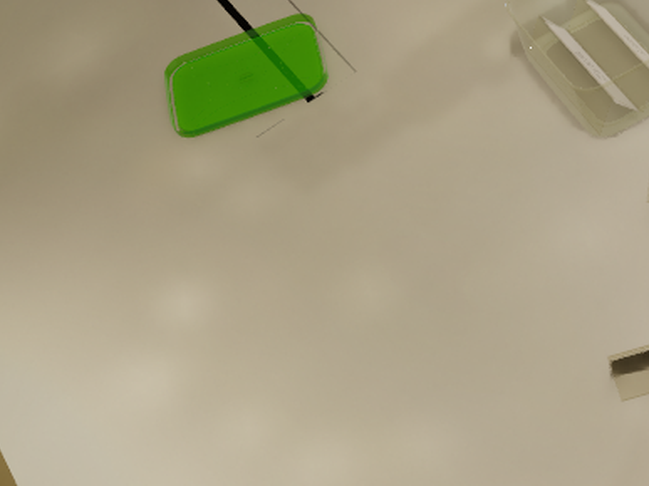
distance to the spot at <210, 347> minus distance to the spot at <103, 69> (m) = -0.41
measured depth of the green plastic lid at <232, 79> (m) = 2.47
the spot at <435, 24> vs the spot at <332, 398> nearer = spot at <332, 398>
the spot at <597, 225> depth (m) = 2.10
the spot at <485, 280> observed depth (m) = 2.10
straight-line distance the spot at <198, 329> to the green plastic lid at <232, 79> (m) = 0.44
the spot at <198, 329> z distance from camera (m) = 2.20
